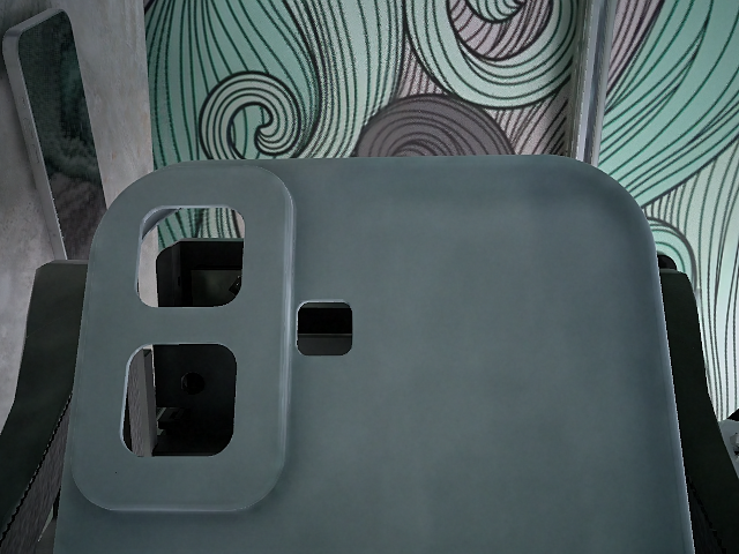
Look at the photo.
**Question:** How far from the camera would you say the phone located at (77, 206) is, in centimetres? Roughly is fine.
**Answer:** approximately 41 cm

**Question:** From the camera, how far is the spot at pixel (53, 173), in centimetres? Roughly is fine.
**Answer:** approximately 38 cm

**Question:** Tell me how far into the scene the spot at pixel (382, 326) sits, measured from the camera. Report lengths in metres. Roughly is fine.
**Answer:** approximately 0.08 m

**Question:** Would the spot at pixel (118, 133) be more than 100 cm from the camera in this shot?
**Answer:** no

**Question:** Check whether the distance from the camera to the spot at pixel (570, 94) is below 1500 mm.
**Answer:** yes

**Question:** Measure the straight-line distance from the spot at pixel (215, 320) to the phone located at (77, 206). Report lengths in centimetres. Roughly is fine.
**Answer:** approximately 37 cm

